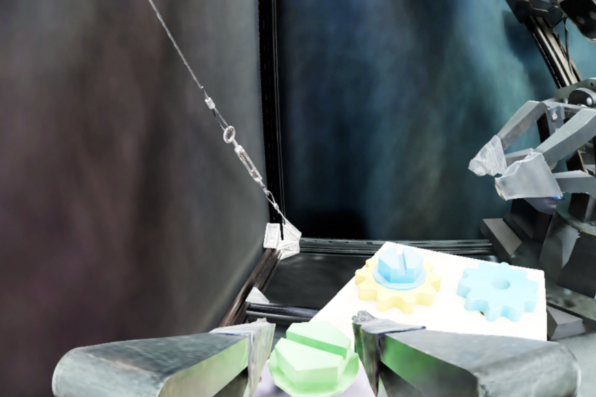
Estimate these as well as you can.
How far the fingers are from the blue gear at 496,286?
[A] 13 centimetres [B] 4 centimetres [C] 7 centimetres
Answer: A
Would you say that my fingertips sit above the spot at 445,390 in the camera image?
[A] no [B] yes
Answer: B
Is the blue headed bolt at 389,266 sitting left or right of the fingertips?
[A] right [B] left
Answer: A
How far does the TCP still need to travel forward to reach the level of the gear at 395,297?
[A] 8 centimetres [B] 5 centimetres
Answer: B
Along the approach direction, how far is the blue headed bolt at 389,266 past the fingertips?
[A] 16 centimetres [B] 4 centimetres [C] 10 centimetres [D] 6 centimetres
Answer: D
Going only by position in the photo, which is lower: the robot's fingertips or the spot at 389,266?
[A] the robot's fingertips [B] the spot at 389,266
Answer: A
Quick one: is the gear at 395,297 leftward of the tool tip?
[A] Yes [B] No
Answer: B
